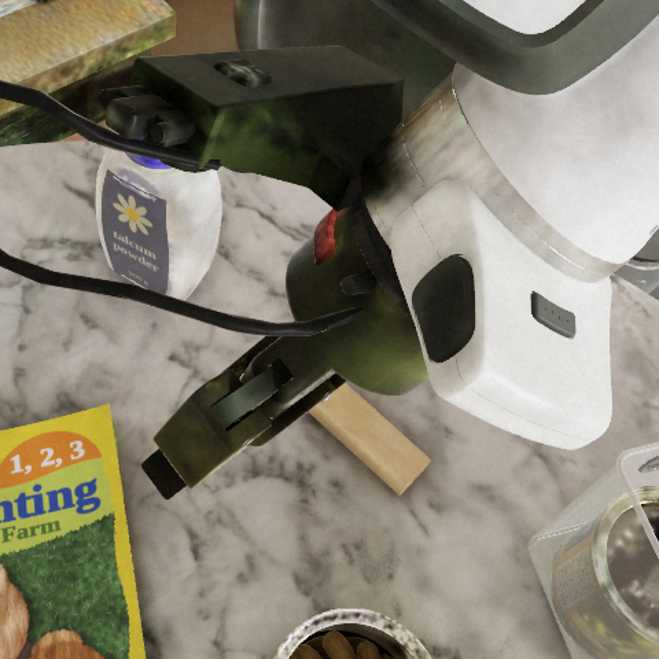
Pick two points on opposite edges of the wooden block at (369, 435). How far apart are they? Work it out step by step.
Real size ≈ 2.7 cm
Opposite edges: (354, 453), (385, 419)
Size in pixels = √((385 − 354)² + (453 − 419)²) = 46 px
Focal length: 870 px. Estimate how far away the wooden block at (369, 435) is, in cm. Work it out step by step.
Depth = focal length × real size / size in pixels = 870 × 2.7 / 46 = 51.1 cm
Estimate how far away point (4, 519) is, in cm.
45.9
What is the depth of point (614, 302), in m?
0.61
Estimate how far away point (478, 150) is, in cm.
26.6
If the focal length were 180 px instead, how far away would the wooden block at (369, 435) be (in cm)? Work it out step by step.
Depth = focal length × real size / size in pixels = 180 × 2.7 / 46 = 10.6 cm
